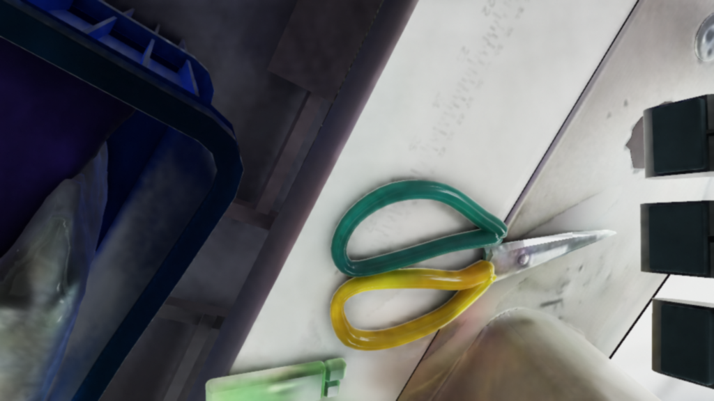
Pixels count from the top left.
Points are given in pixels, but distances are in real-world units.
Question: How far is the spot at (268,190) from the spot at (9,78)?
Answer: About 65.3 centimetres

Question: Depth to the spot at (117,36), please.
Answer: About 82.9 centimetres

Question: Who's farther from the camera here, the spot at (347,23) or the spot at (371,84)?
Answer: The spot at (347,23)

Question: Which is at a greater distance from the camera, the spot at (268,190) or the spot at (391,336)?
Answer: The spot at (268,190)

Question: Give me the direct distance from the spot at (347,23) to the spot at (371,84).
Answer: About 72.9 centimetres

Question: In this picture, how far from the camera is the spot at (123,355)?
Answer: About 38.8 centimetres

